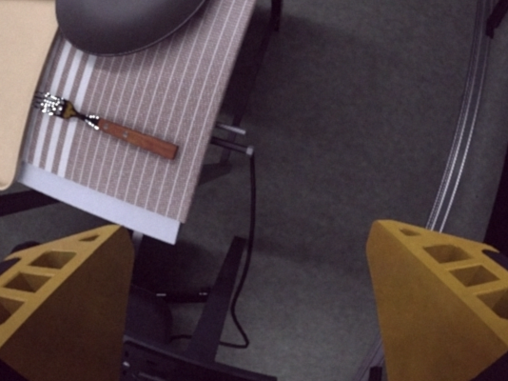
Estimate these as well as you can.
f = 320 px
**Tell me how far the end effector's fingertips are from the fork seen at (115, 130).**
0.272 m, roughly.

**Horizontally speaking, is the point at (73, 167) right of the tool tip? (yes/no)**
No

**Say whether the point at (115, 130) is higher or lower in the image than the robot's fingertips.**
The point at (115, 130) is higher in the image.

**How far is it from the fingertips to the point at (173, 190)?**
Estimated at 0.247 m.

